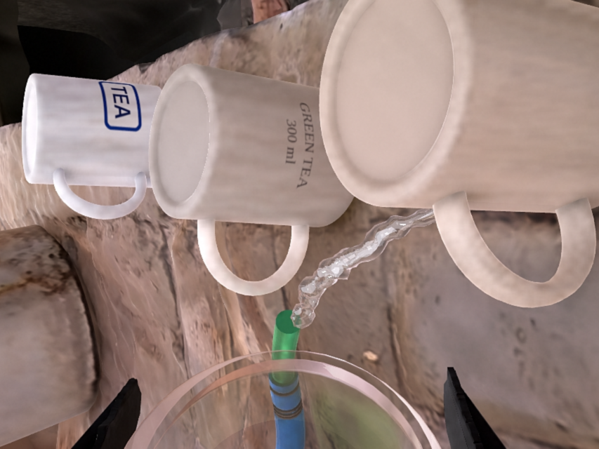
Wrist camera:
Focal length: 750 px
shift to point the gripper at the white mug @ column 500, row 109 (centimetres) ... right by 6.0, up by 2.3
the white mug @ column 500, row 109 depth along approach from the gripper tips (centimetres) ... 9.7
